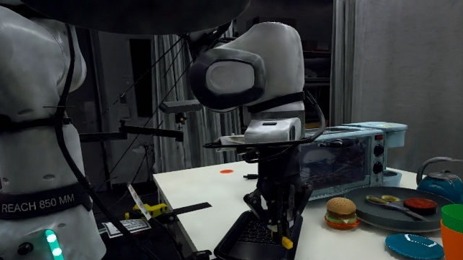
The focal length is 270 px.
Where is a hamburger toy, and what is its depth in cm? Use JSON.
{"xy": [339, 218], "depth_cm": 63.8}
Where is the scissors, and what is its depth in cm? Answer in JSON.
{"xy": [377, 202], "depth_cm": 75.0}
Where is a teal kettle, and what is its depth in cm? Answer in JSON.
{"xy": [458, 190], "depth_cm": 71.7}
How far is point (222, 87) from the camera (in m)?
0.385
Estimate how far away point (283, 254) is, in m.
0.551
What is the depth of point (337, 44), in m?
1.693
